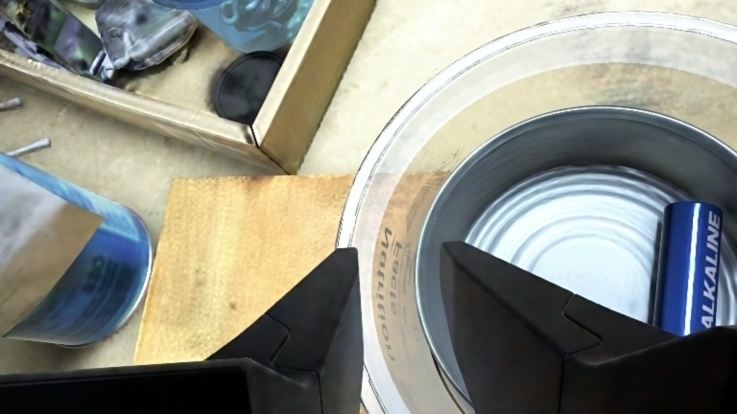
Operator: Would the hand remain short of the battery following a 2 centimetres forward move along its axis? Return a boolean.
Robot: true
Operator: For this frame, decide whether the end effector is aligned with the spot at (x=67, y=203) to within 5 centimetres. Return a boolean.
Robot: false
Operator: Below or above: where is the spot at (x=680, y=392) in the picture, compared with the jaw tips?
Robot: below
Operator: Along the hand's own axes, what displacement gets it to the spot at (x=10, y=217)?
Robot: left: 11.4 centimetres, down: 1.4 centimetres, forward: 6.8 centimetres
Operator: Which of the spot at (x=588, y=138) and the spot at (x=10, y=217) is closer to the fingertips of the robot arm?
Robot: spot at (x=588, y=138)
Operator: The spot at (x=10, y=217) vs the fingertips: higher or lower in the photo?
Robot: higher
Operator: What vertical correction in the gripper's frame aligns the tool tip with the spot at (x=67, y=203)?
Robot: down: 1.6 centimetres
